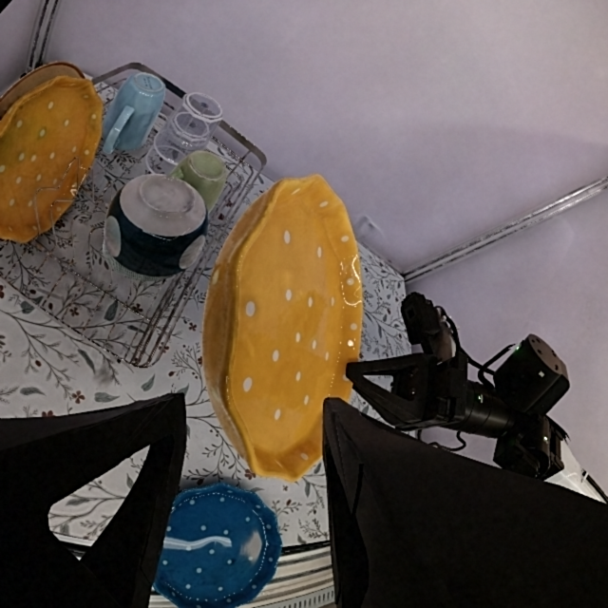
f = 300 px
Please tell me the depth of the bowl at (157, 238) as seen from the camera. Report lengths in inches. Answer: 9.7 inches
the depth at the silver wire dish rack at (246, 142) (inches)? Answer: 18.0 inches
Which is at less depth: the blue mug at (130, 128) or the orange polka dot plate at (280, 382)? Answer: The orange polka dot plate
